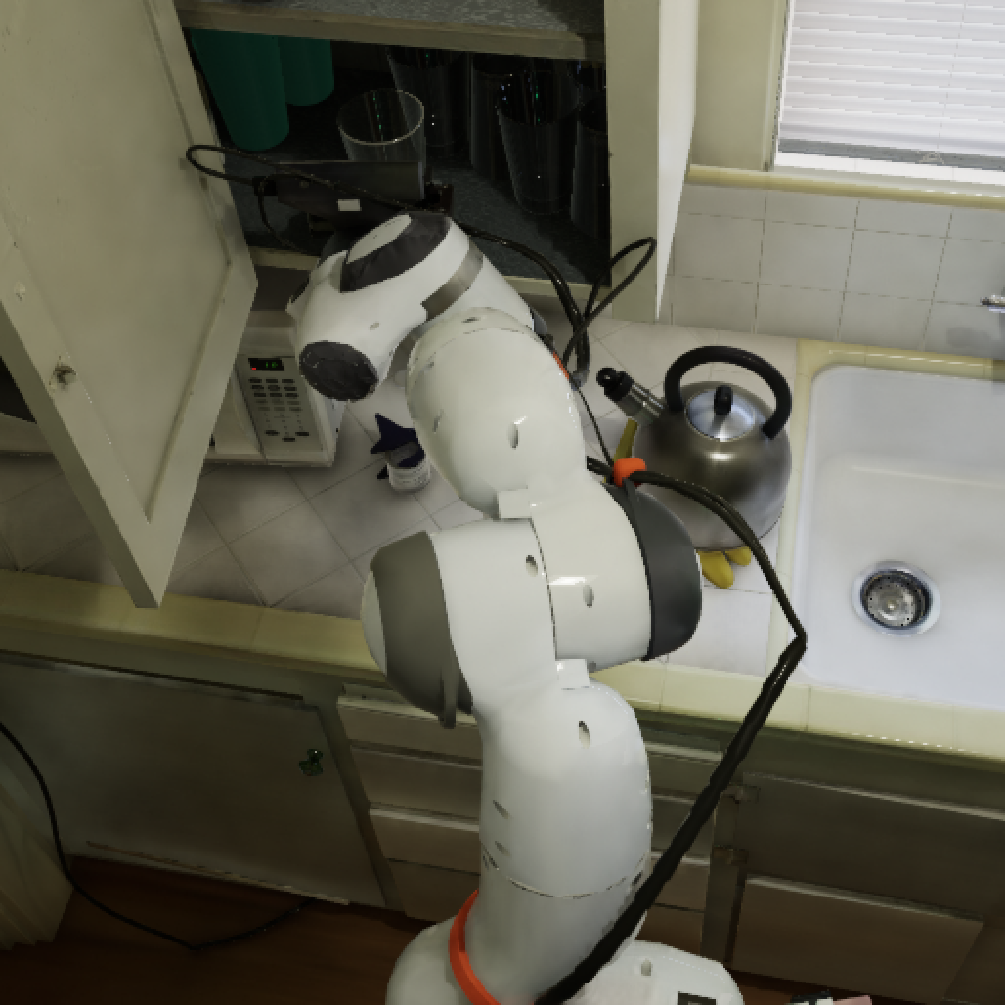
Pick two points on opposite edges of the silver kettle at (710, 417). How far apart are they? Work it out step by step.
True span ≈ 17.5 cm
Edge pixels: (663, 388), (791, 467)
Apparent span = √((791 − 663)² + (467 − 388)²) = 150 px
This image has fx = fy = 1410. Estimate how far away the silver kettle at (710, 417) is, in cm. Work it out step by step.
Distance from the camera = focal length × true span ÷ apparent span = 1410 × 17.5 ÷ 150 = 164.5 cm
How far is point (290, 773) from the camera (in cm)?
185.4
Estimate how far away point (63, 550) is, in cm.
167.7
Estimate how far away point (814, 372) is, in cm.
184.5
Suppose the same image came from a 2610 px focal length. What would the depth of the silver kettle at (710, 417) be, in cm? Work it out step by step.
Distance from the camera = focal length × true span ÷ apparent span = 2610 × 17.5 ÷ 150 = 304.5 cm
